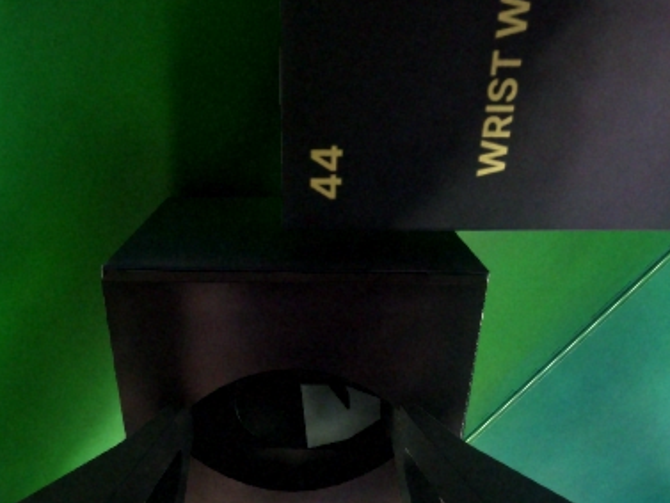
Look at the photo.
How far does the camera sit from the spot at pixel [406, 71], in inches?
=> It's 4.3 inches away.
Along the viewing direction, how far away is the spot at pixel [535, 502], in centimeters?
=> It's 8.4 centimeters away.
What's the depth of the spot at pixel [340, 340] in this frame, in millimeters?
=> Its depth is about 123 millimeters.
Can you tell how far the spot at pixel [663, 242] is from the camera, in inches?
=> The depth is 8.0 inches.
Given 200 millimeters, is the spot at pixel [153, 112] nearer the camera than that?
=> yes
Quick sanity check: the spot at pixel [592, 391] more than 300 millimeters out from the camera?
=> no
